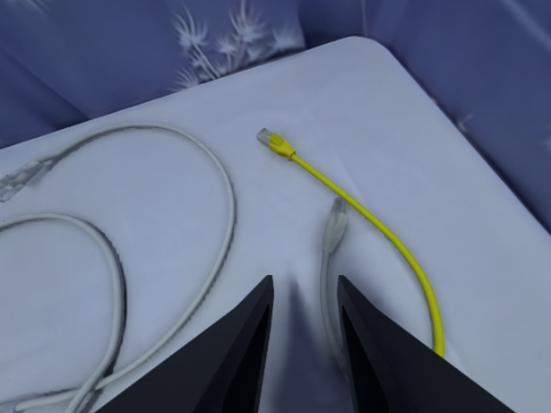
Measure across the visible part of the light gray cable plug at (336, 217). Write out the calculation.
Actual span ≈ 4.3 cm
Opposite edges: (326, 250), (343, 199)
Span in pixels = √((343 - 326)² + (250 - 199)²) = 54 px
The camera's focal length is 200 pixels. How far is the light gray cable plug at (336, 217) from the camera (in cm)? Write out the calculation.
Depth = focal length · actual span / span in pixels = 200 · 4.3 / 54 = 15.9 cm
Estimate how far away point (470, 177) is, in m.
0.17
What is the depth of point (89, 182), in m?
0.18
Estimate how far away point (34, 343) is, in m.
0.14
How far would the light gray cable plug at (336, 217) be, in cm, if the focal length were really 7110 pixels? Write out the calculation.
Depth = focal length · actual span / span in pixels = 7110 · 4.3 / 54 = 566.2 cm
